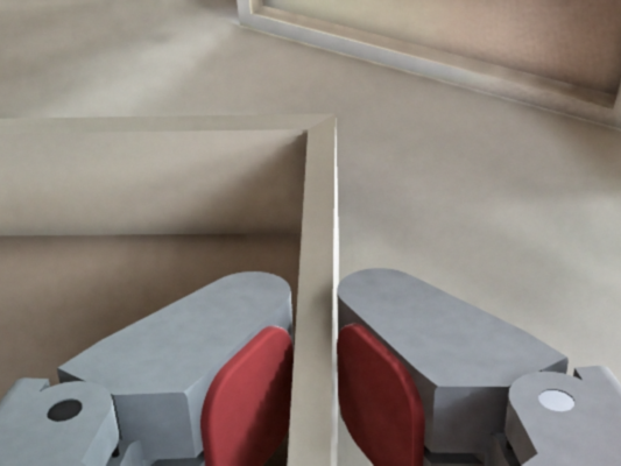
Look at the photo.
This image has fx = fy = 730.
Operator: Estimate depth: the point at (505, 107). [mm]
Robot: ~321 mm
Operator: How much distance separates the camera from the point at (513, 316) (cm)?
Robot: ~23.4 cm
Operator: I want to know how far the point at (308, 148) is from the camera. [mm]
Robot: ~210 mm
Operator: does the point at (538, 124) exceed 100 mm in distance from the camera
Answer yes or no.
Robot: Yes
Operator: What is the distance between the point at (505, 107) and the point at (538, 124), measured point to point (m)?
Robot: ~0.018 m
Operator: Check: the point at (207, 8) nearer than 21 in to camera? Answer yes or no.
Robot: Yes
